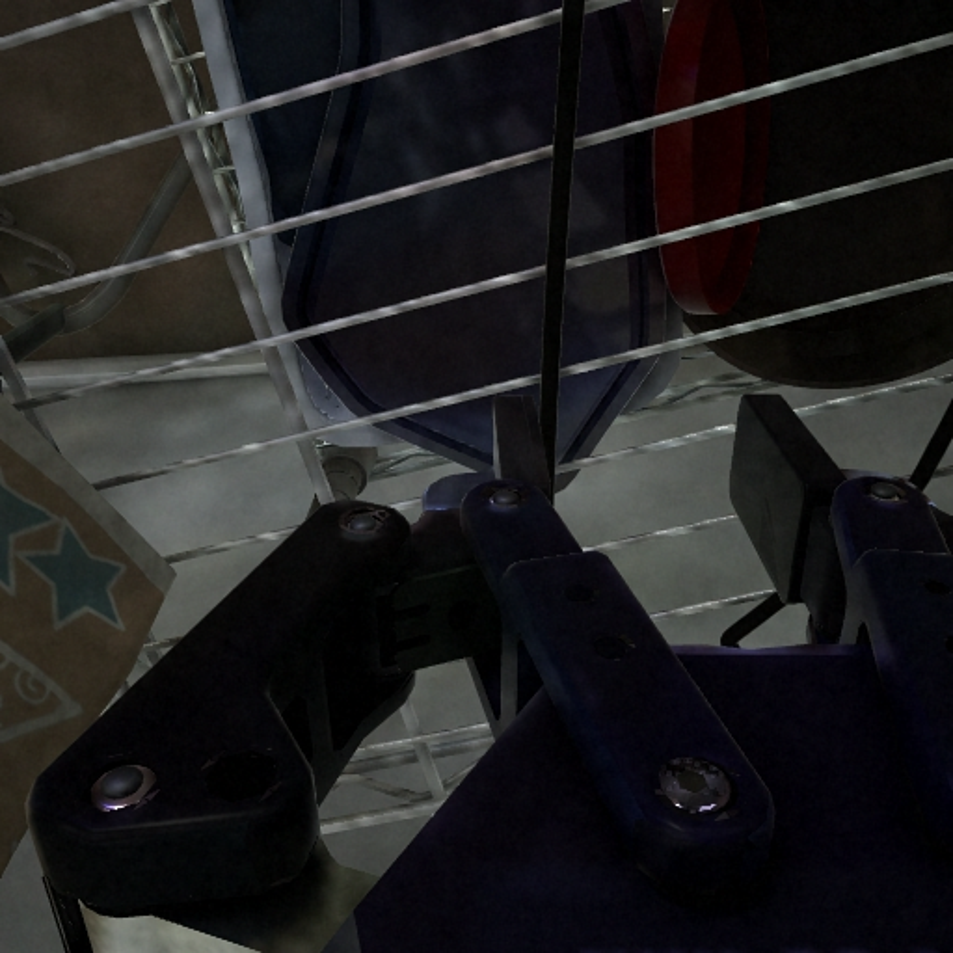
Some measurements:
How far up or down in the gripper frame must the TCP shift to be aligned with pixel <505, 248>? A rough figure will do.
down by 0.03 meters
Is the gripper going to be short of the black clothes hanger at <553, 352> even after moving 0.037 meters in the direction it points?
yes
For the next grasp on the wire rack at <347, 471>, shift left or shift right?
left
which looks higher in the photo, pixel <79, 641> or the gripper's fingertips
the gripper's fingertips
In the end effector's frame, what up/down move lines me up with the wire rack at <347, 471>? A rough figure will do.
down by 0.20 meters
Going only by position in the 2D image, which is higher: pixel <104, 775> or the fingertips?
the fingertips
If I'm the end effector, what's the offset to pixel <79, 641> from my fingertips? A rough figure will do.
left by 0.12 meters, down by 0.07 meters, forward by 0.03 meters
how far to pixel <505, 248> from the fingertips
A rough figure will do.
about 0.27 meters
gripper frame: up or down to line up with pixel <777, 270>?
down
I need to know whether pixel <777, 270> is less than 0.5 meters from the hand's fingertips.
yes
